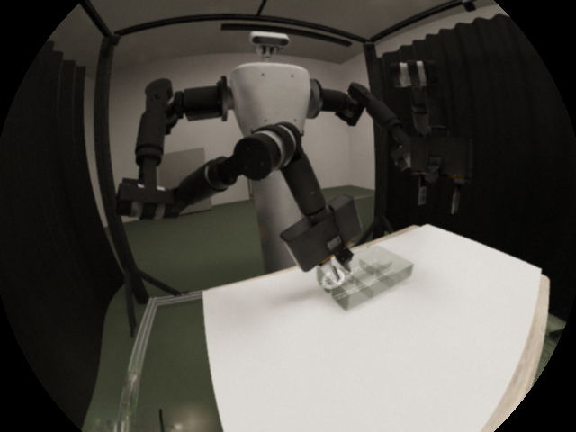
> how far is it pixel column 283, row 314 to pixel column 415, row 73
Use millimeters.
538
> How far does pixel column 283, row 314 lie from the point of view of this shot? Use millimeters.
346
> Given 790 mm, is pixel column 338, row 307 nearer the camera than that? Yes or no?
yes
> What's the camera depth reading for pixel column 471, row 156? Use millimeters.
267
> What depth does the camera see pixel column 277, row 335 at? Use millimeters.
298
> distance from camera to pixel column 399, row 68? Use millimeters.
304
